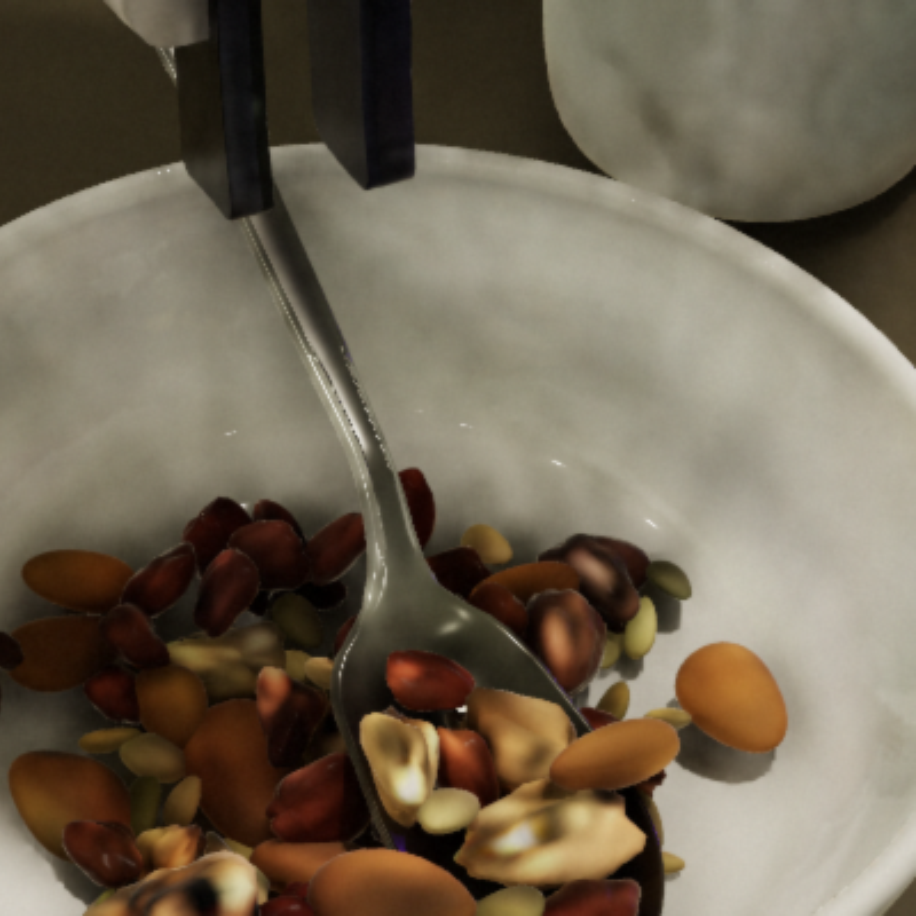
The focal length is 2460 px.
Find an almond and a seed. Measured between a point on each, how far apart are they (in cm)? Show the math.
Almond: pixel (727, 672), depth: about 35.2 cm
Seed: pixel (456, 770), depth: about 33.8 cm
Difference in the image plane: about 4.2 cm
Depth difference = 35.2 - 33.8 = 1.4 cm
Distance = sqrt(difference in the image plane^2 + depth difference^2) = sqrt(4.2^2 + 1.4^2) = 4.4 cm
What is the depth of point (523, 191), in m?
0.375
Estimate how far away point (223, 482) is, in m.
0.396
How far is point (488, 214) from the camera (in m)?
0.379
